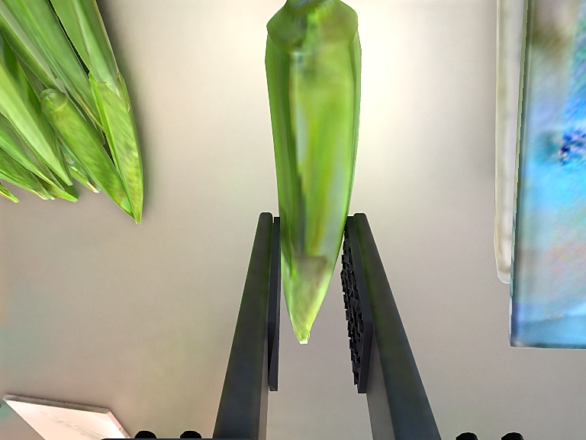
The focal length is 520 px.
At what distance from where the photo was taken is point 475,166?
0.352m

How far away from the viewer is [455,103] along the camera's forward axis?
321mm

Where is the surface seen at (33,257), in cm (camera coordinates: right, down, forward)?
(-26.4, 3.8, 53.0)

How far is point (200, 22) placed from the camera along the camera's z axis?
0.314 m

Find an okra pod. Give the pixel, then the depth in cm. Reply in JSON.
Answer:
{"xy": [309, 112], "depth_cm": 12.5}

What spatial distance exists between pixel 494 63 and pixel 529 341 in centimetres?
15.7

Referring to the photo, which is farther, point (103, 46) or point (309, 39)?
point (103, 46)

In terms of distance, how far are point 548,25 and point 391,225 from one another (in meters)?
0.247

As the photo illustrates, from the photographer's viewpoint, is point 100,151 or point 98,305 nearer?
point 100,151

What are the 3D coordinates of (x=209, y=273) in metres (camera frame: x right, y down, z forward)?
(-0.079, 0.050, 0.494)

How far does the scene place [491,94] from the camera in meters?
0.313

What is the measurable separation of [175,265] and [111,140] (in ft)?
0.527

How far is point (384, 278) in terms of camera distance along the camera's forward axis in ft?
0.446

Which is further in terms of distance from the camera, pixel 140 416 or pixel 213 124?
pixel 140 416

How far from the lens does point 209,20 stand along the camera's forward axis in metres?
0.312

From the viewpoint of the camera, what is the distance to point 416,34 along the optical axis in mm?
295

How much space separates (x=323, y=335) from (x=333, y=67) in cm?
44.7

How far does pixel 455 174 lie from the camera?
0.360m
